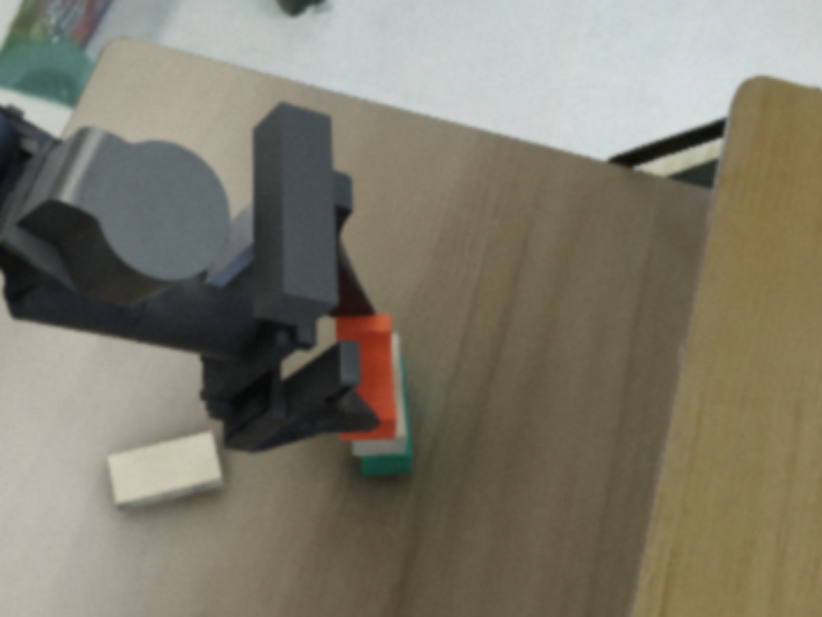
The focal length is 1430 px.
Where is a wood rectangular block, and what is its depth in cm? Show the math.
Position in the image: (194, 461)
Endpoints: (112, 483), (218, 458)
Size in pixels = sqrt((218 - 112)^2 + (483 - 458)^2) = 109 px
True size ≈ 6.0 cm
Distance = focal length * true size / size in pixels = 1430 * 6.0 / 109 = 78.7 cm
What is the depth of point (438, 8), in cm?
184.6
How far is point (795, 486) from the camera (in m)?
0.691
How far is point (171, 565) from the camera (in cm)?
79.3
